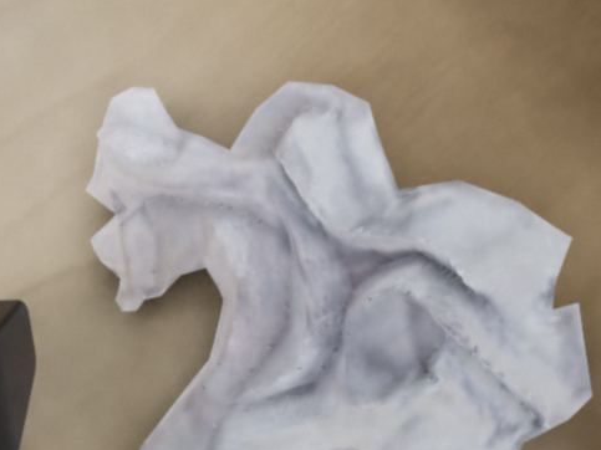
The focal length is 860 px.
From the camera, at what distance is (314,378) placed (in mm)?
142

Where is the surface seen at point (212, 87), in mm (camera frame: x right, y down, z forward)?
(-19, -29, 183)

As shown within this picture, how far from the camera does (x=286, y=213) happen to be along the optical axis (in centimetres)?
13.9

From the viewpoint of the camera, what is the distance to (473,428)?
0.413 ft

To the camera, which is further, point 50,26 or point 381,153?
point 50,26

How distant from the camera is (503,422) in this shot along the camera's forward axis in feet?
0.424

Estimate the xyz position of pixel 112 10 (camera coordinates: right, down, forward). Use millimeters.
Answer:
(-41, -47, 187)

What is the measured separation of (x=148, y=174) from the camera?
0.462 ft

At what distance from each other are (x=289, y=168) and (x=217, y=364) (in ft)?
0.112

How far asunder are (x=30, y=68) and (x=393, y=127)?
0.079 meters

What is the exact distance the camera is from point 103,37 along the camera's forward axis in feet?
0.609

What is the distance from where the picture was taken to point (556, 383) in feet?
0.440

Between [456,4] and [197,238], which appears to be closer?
[197,238]

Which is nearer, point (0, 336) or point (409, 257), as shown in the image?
point (0, 336)

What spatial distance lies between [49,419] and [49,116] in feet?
0.210

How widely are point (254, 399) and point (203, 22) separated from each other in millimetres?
87

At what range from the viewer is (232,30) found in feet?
0.612
